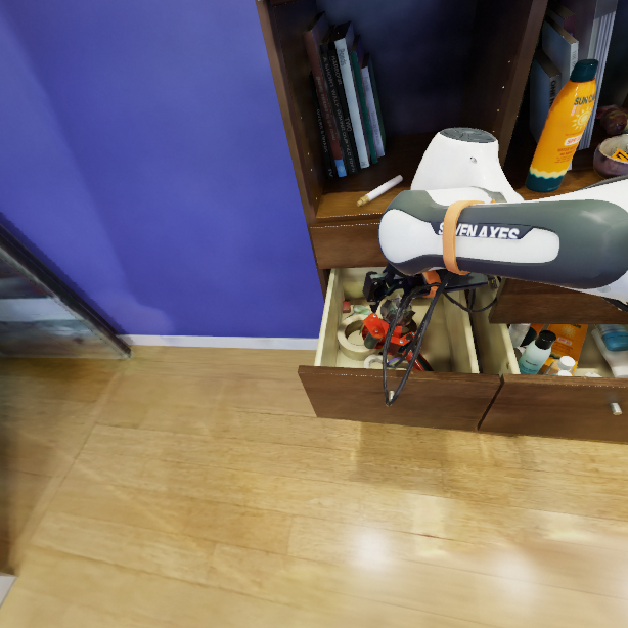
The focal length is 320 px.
<question>is the books seen at <372, 98> nearer to camera compared to the orange sunscreen bottle seen at <566, 140></question>
<answer>no</answer>
<question>How far into the scene is pixel <457, 456>, counting from the camera? Measure in m. Answer in a sentence.</question>
<answer>The scene depth at pixel <457, 456> is 1.323 m.</answer>
<question>Between the reddish brown book seen at <313, 42> and pixel <363, 487>, what's closest to the camera? Answer in a sentence.</question>
<answer>In the depth comparison of the reddish brown book seen at <313, 42> and pixel <363, 487>, the closer one is the reddish brown book seen at <313, 42>.</answer>
